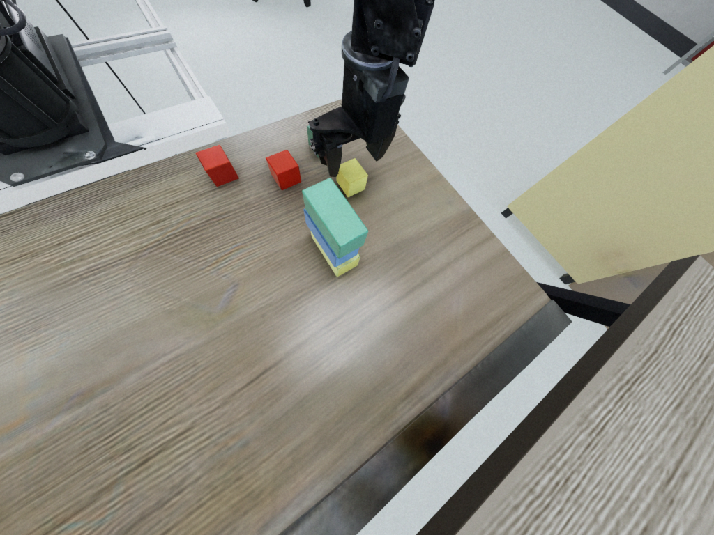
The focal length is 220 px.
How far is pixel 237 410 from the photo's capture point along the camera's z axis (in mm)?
206

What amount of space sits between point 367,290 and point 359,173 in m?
0.14

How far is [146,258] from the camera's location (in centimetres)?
24.0

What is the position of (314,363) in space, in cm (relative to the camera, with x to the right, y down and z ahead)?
(-4.4, 9.8, 22.6)

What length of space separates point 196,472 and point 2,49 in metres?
0.44

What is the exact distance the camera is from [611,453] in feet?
0.37

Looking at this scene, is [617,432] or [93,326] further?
[93,326]

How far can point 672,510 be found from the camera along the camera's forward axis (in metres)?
0.11

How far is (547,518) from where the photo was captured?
101 mm

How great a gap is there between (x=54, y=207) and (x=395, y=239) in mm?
387

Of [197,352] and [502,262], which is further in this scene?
[502,262]

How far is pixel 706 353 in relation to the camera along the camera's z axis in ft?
0.45

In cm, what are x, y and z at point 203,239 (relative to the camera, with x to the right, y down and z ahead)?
(-17.6, -3.1, 25.4)

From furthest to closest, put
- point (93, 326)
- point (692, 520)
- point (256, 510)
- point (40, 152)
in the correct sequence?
point (40, 152)
point (93, 326)
point (256, 510)
point (692, 520)

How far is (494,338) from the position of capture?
0.26 m

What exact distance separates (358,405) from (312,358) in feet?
0.21

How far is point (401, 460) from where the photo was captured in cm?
20.4

